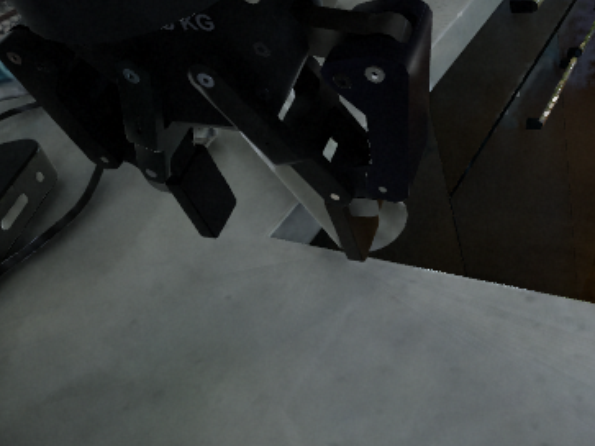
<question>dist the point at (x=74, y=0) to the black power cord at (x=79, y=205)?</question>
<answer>around 0.388 m</answer>
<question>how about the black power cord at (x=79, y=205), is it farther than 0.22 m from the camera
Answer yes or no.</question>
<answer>yes</answer>
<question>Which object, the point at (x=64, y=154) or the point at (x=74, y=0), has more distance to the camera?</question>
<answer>the point at (x=64, y=154)</answer>
